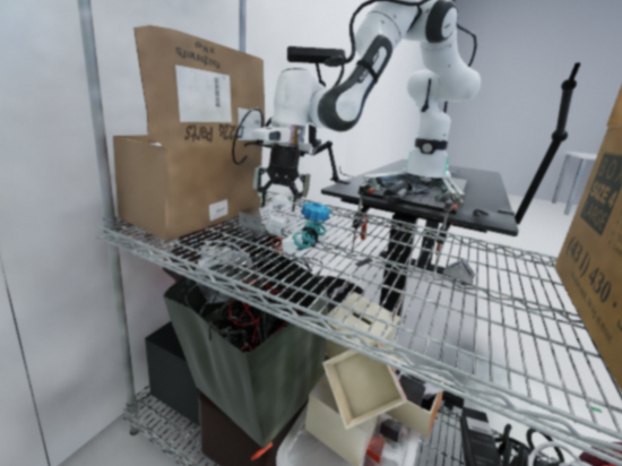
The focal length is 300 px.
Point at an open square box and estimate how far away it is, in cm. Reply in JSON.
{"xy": [379, 385], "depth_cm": 64.3}
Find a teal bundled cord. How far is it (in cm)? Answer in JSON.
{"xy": [294, 242], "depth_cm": 61.3}
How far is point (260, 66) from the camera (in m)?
0.825
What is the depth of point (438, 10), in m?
0.775
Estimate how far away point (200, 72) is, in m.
0.643
